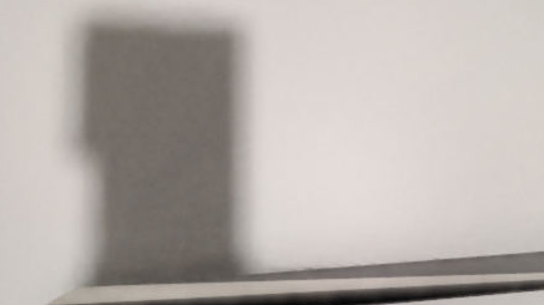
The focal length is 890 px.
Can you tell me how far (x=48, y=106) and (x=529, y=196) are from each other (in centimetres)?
9.0

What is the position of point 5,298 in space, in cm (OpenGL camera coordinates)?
(-4.4, -2.4, -15.0)

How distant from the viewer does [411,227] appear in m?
0.16

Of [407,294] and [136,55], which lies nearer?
[407,294]

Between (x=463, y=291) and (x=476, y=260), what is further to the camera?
(x=476, y=260)

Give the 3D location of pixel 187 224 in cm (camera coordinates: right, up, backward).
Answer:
(-1.5, -1.3, -15.6)

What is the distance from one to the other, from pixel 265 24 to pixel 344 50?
16 mm

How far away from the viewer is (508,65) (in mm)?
171

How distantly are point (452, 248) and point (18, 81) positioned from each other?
8.3cm

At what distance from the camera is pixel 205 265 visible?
156 mm

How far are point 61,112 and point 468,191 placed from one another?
7.5 centimetres

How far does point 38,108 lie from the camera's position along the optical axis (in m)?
0.15

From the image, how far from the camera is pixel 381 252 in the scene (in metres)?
0.16

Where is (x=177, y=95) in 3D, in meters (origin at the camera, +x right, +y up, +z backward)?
(-0.017, 0.010, -0.159)

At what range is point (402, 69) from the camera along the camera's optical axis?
0.17 metres

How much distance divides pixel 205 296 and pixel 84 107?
0.07m

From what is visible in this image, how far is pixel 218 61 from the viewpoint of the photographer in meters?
0.16

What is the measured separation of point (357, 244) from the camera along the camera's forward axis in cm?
16.1

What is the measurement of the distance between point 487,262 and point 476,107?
3.6 cm

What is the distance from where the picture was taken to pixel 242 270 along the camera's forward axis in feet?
0.52

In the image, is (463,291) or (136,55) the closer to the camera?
(463,291)
